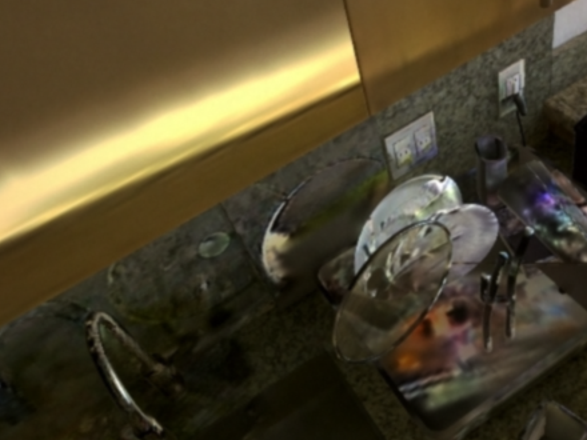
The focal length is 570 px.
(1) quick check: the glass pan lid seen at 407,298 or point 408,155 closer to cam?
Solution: The glass pan lid seen at 407,298
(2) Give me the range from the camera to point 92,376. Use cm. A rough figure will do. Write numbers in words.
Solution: One hundred six centimetres
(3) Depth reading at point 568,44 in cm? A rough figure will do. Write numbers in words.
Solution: One hundred twelve centimetres
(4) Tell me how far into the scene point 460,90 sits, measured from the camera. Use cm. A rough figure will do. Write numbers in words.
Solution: One hundred four centimetres
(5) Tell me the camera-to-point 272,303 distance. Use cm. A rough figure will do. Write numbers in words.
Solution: One hundred seventeen centimetres
